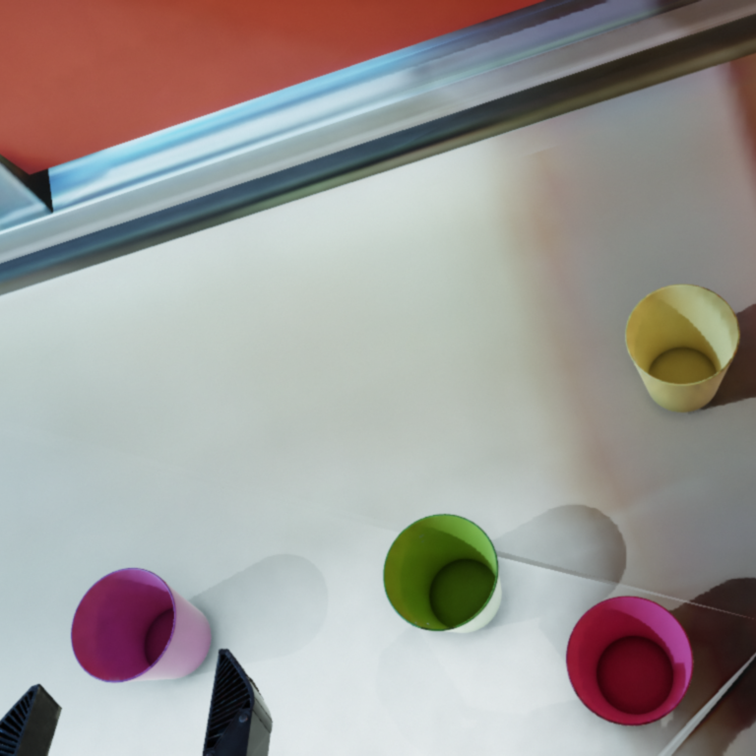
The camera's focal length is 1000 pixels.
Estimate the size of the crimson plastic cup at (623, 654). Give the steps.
True size ~ 7.5 cm
Endpoints: (583, 614), (676, 707)
Size in the image = sqrt((676 - 583)**2 + (707 - 614)**2) = 132 px
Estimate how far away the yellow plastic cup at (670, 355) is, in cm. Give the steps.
True size ~ 8.8 cm
Endpoints: (650, 396), (706, 288)
Size in the image = sqrt((706 - 650)**2 + (396 - 288)**2) = 122 px
Depth = focal length * true size / size in the image = 1000 * 8.8 / 122 = 72.1 cm
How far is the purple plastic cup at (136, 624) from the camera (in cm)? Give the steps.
True size ~ 9.3 cm
Endpoints: (70, 629), (206, 619)
Size in the image = sqrt((206 - 70)**2 + (629 - 619)**2) = 136 px
Depth = focal length * true size / size in the image = 1000 * 9.3 / 136 = 68.4 cm
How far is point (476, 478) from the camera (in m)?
0.748
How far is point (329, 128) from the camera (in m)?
0.848
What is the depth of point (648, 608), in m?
0.622
